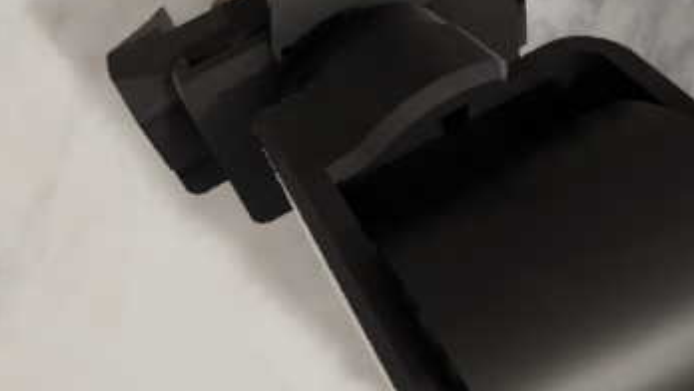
At what distance from the camera does the surface at <553, 60> appear?
Answer: about 5.0 in
Is the surface at <451, 314> in excess of 2 in from the lens? (Y/N)
Answer: Y
Distance of the surface at <158, 184> from camera < 5 in? (Y/N)
Answer: N
Under 11 in from the camera, the surface at <437, 112>? (Y/N)
Answer: Y
Which has more distance from the camera: the surface at <178, 320> or the surface at <549, 58>?
Answer: the surface at <178, 320>
Estimate the distance between the camera and the surface at <268, 118>.
Answer: about 5.3 in
I need the actual distance from the surface at <158, 184> to the surface at <178, 320>, not the on-screen one.
Answer: about 2.8 in
